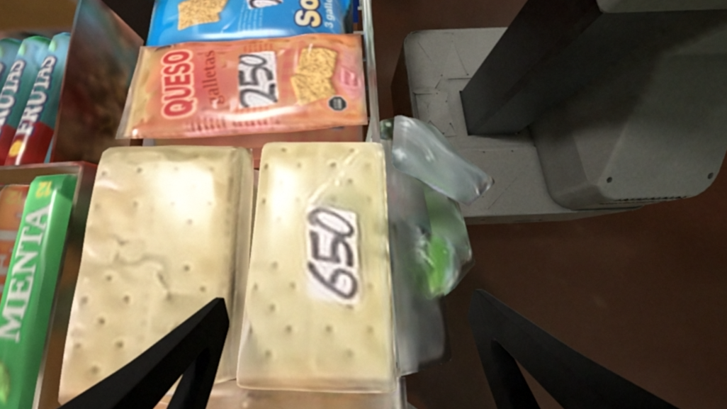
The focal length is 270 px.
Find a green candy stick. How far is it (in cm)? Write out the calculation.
Position in the image: (15, 407)
Opposite edges: (0, 304), (49, 314)
Span in the image = √((49 - 0)² + (314 - 304)²) = 50 px
Actual span ≈ 1.8 cm
Depth = focal length × actual span / span in the image = 270 × 1.8 / 50 = 9.7 cm
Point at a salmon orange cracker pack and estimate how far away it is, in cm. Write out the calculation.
Position in the image: (330, 64)
Opposite edges: (127, 94), (364, 78)
Span in the image = √((364 - 127)² + (94 - 78)²) = 238 px
Actual span ≈ 12.0 cm
Depth = focal length × actual span / span in the image = 270 × 12.0 / 238 = 13.6 cm
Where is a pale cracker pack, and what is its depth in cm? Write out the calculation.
Position in the image: (348, 325)
Opposite edges: (317, 391), (318, 142)
Span in the image = √((318 - 317)² + (391 - 142)²) = 249 px
Actual span ≈ 9.2 cm
Depth = focal length × actual span / span in the image = 270 × 9.2 / 249 = 10.0 cm
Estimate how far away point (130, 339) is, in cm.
9.8
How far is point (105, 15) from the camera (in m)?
0.162
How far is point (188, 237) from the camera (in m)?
0.108
